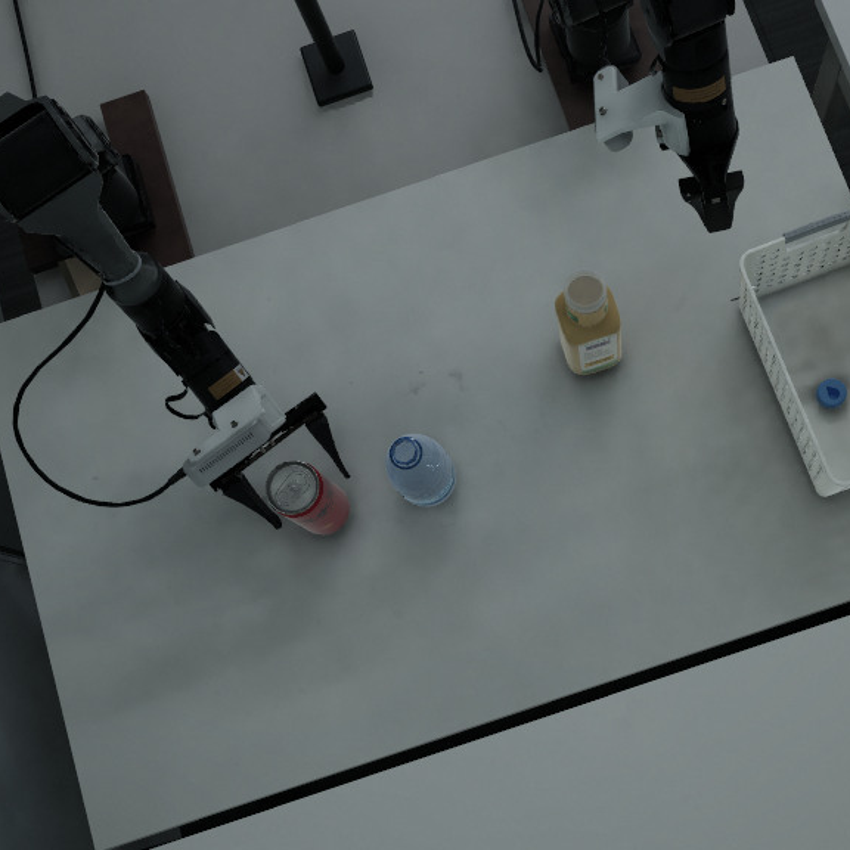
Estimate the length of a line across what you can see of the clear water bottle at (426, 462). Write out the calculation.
True span ≈ 6.3 cm
Endpoints: (398, 491), (442, 447)
Span in the image = √((442 - 398)² + (491 - 447)²) = 62 px
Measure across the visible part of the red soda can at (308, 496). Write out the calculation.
True span ≈ 5.4 cm
Endpoints: (290, 519), (324, 476)
Span in the image = √((324 - 290)² + (519 - 476)²) = 55 px
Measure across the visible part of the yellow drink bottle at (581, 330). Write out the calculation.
True span ≈ 6.5 cm
Endpoints: (559, 335), (621, 324)
Span in the image = √((621 - 559)² + (335 - 324)²) = 63 px
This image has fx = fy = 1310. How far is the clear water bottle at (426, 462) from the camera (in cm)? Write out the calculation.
Distance from the camera = focal length · true span / span in the image = 1310 · 6.3 / 62 = 133.1 cm
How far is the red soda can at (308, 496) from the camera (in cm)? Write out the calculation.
Distance from the camera = focal length · true span / span in the image = 1310 · 5.4 / 55 = 128.6 cm
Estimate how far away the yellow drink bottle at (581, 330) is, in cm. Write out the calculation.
Distance from the camera = focal length · true span / span in the image = 1310 · 6.5 / 63 = 135.2 cm
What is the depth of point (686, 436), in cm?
141.4
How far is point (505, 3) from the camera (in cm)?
158.7
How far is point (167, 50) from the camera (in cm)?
160.8
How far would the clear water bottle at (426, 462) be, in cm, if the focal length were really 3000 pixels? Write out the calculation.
Distance from the camera = focal length · true span / span in the image = 3000 · 6.3 / 62 = 304.8 cm
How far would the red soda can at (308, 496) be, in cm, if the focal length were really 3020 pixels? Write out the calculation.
Distance from the camera = focal length · true span / span in the image = 3020 · 5.4 / 55 = 296.5 cm
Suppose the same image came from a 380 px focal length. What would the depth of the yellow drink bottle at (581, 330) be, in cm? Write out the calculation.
Distance from the camera = focal length · true span / span in the image = 380 · 6.5 / 63 = 39.2 cm
